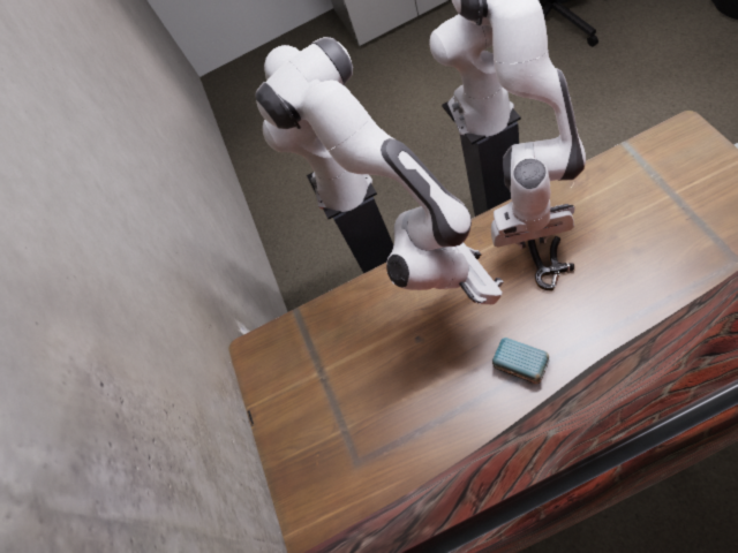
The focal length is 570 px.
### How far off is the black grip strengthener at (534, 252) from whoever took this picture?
4.9 ft

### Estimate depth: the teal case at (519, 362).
4.4 ft

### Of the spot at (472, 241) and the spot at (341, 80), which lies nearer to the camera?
The spot at (341, 80)

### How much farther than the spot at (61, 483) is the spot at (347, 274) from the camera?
6.4 ft

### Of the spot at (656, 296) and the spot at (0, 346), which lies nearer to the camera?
The spot at (0, 346)

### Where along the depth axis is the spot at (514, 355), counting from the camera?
4.4 ft

